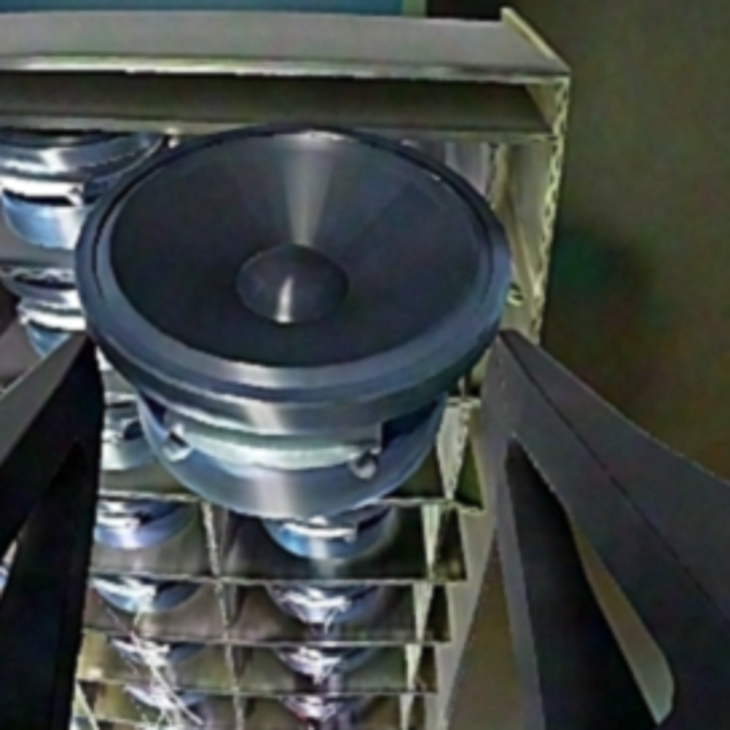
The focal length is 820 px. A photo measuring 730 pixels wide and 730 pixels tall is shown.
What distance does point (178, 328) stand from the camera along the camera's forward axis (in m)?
0.098

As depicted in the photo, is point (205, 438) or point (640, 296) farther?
point (640, 296)

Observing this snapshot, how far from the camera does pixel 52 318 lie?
0.694ft

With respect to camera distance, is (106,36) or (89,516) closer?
(89,516)

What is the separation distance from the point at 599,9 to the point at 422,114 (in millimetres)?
882

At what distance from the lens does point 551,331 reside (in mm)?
1239

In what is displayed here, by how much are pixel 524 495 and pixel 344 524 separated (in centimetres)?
17.0

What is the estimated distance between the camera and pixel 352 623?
0.314 metres

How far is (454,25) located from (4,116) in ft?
0.409

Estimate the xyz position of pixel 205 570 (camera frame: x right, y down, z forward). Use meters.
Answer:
(-0.054, 0.074, 0.280)

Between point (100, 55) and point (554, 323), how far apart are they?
1121mm

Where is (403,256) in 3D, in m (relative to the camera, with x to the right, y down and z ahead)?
(0.005, -0.015, 0.115)

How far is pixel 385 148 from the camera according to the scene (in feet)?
0.413

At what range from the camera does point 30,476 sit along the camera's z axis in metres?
0.081

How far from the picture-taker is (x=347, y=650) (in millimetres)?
315

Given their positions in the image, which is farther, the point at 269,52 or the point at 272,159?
the point at 269,52

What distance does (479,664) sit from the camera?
1848mm
